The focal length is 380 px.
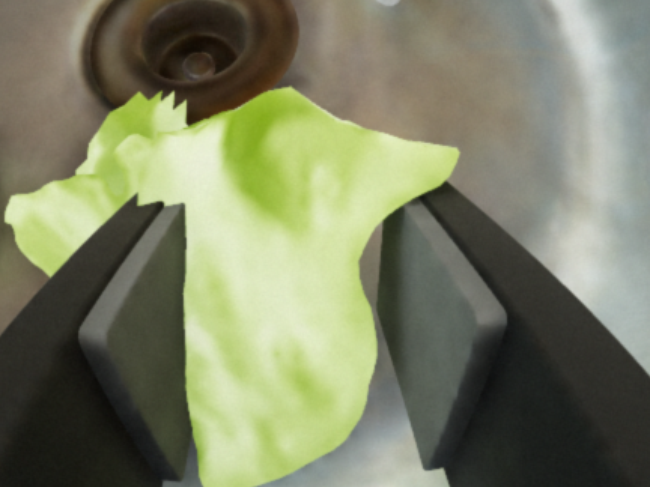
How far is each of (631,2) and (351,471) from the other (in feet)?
0.693

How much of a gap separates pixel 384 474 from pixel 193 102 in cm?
13.5

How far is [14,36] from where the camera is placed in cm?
9.4

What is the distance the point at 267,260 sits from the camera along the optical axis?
0.054 meters

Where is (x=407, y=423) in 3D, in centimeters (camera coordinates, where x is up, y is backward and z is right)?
(-5.6, -10.6, 2.6)

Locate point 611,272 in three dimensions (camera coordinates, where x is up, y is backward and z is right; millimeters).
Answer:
(-11, -108, 103)

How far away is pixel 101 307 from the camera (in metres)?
0.030

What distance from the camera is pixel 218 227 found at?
0.053 metres

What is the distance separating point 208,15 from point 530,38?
5.58 inches

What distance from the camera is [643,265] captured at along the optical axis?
0.098m

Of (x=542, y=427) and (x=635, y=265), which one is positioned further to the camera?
(x=635, y=265)

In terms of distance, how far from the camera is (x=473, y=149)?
0.123 metres

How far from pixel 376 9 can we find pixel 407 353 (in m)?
0.129

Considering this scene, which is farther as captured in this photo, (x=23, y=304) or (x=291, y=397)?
(x=23, y=304)

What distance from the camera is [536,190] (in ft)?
0.409

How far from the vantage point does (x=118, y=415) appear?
32 mm

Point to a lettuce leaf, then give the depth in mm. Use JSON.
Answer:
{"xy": [294, 256], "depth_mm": 53}

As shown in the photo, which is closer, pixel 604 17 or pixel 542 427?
pixel 542 427
